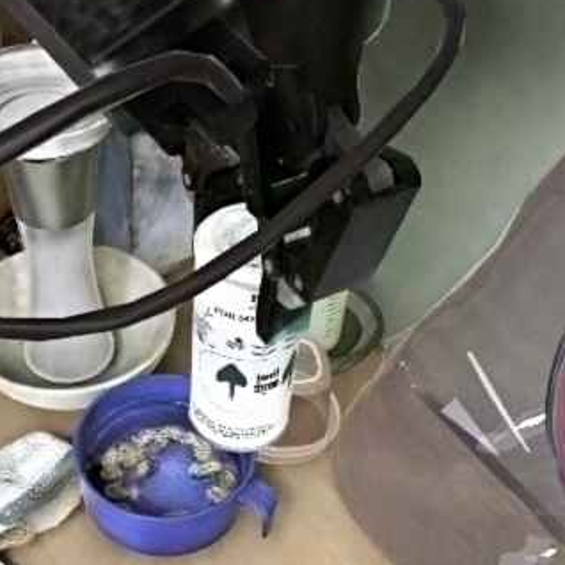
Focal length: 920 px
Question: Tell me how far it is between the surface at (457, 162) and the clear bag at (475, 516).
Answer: ~20.4 centimetres

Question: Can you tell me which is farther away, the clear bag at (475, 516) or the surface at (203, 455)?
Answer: The surface at (203, 455)

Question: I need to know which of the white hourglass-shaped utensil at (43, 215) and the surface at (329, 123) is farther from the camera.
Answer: The white hourglass-shaped utensil at (43, 215)

